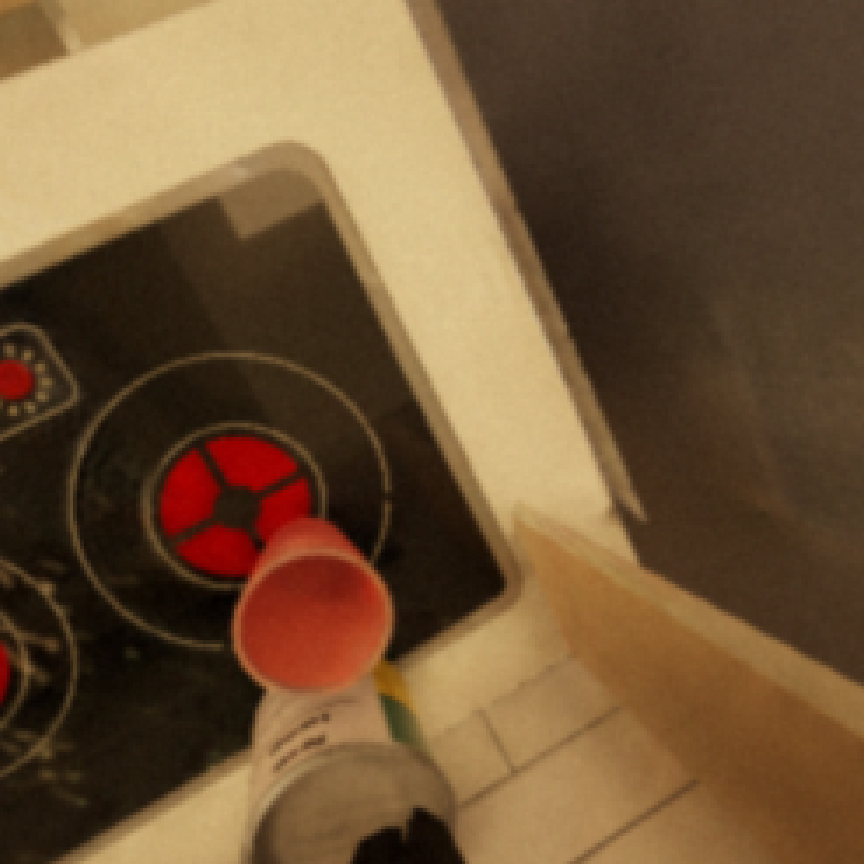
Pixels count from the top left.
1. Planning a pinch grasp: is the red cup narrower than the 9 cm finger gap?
Yes
